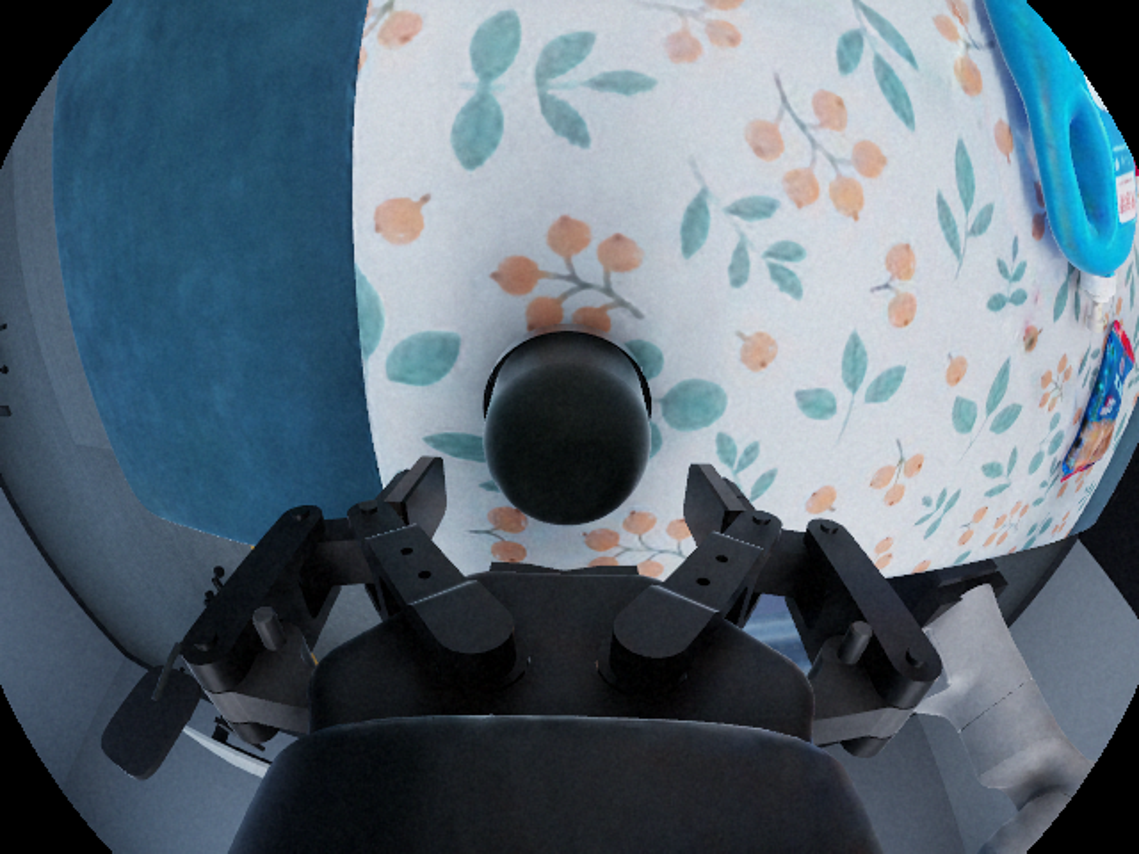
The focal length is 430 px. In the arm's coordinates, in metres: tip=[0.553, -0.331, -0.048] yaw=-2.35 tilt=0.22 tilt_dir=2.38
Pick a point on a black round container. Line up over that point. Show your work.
Black round container: at (600, 442)
Going straight down, the gripper lands at: (565, 465)
Gap right in the picture ≈ 0.012 m
Gap up in the picture ≈ 0.011 m
Picture right, in the arm's axes = (cos(yaw), sin(yaw)) = (cos(-2.35), sin(-2.35)) = (-0.703, -0.711)
Picture up, in the arm's axes = (-sin(yaw), cos(yaw)) = (0.711, -0.703)
Move = gap right * picture right + gap up * picture up = 0.012 * (-0.703, -0.711) + 0.011 * (0.711, -0.703) = (-0.001, -0.016) m
New position = tip + move = (0.553, -0.331) + (-0.001, -0.016) = (0.552, -0.347) m
Distance to move = sqrt((-0.001)^2 + (-0.016)^2) = 0.016 m
Lined up to begin with (within 0.02 m)? 0.016 < 0.02, so yes
